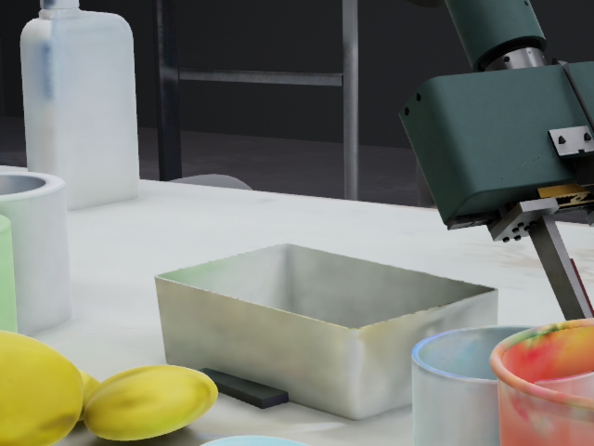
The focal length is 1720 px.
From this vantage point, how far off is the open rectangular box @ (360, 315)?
roughly 1167 mm
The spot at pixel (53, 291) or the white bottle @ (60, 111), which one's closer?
the spot at pixel (53, 291)
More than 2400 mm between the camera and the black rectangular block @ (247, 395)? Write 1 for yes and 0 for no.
0
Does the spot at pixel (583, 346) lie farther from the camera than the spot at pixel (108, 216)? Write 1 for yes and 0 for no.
0
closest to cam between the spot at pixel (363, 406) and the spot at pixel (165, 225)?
the spot at pixel (363, 406)
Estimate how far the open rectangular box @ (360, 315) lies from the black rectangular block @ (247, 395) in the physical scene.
roughly 143 mm
